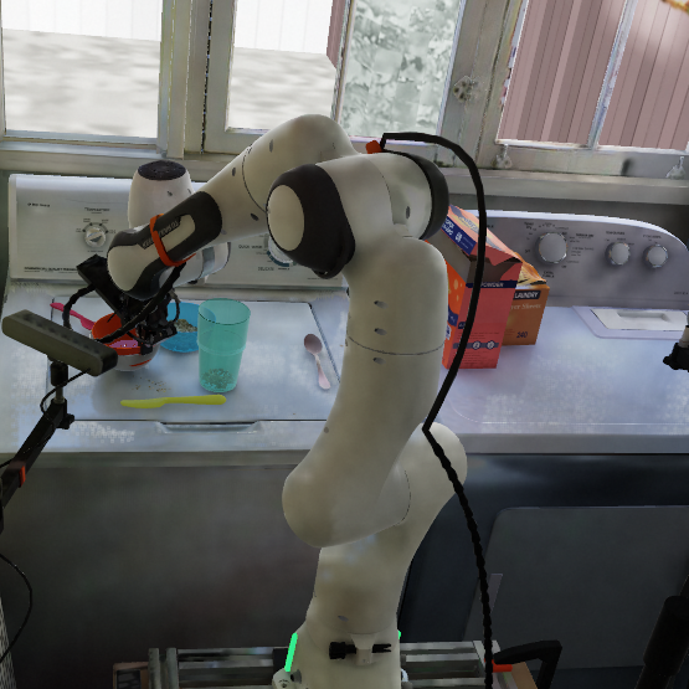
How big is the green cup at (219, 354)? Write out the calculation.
True size ≈ 16.0 cm
Endpoints: (216, 392), (225, 298)
Apparent size = √((225 - 216)² + (392 - 298)²) = 94 px
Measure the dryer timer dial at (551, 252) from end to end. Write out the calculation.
True size ≈ 6.8 cm
Endpoints: (551, 232), (551, 264)
Apparent size = 264 - 232 = 32 px
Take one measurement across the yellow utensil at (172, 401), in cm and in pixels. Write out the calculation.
True size ≈ 17.2 cm
Endpoints: (121, 404), (225, 399)
Apparent size = √((225 - 121)² + (404 - 399)²) = 104 px
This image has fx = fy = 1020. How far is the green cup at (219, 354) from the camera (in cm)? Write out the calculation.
Distance = focal length · true size / apparent size = 1020 · 16.0 / 94 = 173.6 cm
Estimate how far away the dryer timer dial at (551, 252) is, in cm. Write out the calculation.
Distance = focal length · true size / apparent size = 1020 · 6.8 / 32 = 216.8 cm
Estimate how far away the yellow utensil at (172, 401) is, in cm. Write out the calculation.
Distance = focal length · true size / apparent size = 1020 · 17.2 / 104 = 168.7 cm
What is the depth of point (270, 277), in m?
2.074
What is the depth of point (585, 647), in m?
2.029
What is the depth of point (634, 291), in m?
2.229
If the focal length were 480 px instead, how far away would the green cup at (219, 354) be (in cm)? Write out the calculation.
Distance = focal length · true size / apparent size = 480 · 16.0 / 94 = 81.7 cm
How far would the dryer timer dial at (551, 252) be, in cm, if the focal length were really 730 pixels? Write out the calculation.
Distance = focal length · true size / apparent size = 730 · 6.8 / 32 = 155.1 cm
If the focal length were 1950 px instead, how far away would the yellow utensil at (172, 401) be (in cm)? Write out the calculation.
Distance = focal length · true size / apparent size = 1950 · 17.2 / 104 = 322.5 cm
